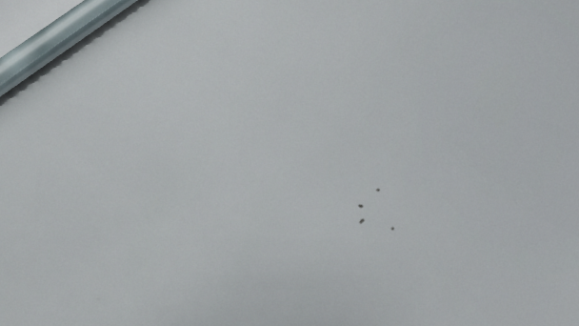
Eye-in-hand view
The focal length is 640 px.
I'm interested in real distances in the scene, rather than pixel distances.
A straight line from the point at (345, 85) to the point at (346, 62) would be 0.009 metres long.
The point at (503, 188) and the point at (463, 269) are 0.039 metres apart.
Measured in 3D, the distance from the point at (480, 319) to the point at (59, 176) is 0.185 metres.
Relative to the camera, the point at (215, 259) sits at a depth of 0.253 metres.
